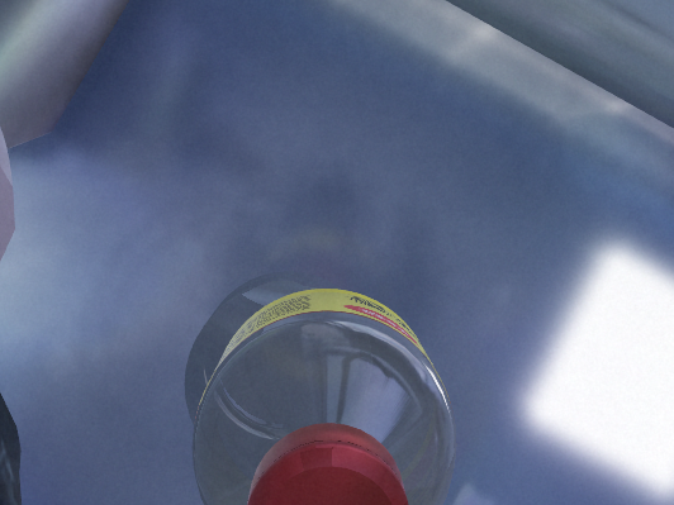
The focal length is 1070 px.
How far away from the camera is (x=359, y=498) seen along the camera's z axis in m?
0.186

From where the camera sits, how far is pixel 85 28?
0.325m

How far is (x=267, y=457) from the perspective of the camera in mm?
201

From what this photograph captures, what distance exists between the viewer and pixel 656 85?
0.331 metres

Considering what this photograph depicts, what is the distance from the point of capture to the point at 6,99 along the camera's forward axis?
282mm

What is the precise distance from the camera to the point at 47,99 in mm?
333

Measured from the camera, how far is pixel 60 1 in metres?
0.274

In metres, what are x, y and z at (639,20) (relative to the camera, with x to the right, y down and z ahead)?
(0.079, -0.061, 0.274)

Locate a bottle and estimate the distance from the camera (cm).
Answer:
(281,362), 22.7 cm

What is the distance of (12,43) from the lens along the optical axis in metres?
0.253
